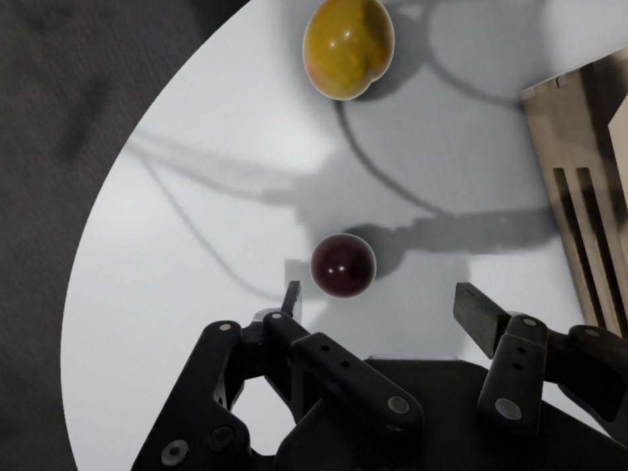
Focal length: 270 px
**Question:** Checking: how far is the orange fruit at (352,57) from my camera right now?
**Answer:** 0.164 m.

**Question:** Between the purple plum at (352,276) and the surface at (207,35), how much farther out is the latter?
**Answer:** 0.676 m.

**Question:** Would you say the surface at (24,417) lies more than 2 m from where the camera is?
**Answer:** No.

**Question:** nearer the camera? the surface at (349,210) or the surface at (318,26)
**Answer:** The surface at (318,26).

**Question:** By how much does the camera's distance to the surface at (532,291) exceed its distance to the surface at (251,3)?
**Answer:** 0.044 m.

